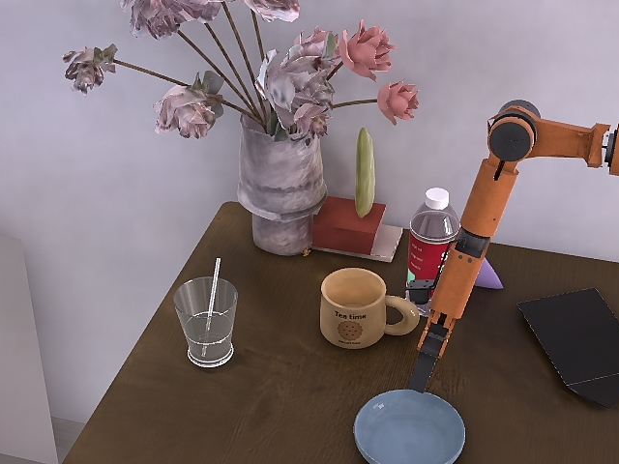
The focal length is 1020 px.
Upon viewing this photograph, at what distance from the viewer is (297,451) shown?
4.168ft

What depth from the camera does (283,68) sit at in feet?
4.337

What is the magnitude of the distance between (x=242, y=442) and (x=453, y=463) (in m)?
0.263

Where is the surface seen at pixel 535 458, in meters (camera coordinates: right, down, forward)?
(0.278, 0.279, 1.256)

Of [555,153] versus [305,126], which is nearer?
[555,153]

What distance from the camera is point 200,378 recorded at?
54.18 inches

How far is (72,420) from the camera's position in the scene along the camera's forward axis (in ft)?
7.200

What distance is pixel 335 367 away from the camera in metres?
1.389

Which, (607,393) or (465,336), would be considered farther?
(465,336)

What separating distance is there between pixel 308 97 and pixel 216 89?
0.144 m

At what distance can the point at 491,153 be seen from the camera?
115.7 centimetres

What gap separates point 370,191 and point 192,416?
0.439 meters

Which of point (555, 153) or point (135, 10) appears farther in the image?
point (135, 10)

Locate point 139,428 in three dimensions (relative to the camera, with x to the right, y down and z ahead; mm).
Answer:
(-216, 250, 1305)

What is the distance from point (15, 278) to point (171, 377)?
0.691m

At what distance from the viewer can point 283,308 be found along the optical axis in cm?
148.8

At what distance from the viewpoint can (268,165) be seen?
148.2 centimetres

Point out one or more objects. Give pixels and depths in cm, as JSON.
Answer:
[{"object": "tan mug", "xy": [360, 298], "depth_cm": 147.1}, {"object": "flower vase", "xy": [279, 179], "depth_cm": 149.3}, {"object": "green rounded slab", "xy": [362, 183], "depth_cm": 147.5}, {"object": "black flat case", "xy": [590, 340], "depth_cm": 140.4}, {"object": "white booklet", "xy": [384, 252], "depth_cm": 157.5}, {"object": "clear glass", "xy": [218, 344], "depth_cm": 136.9}]
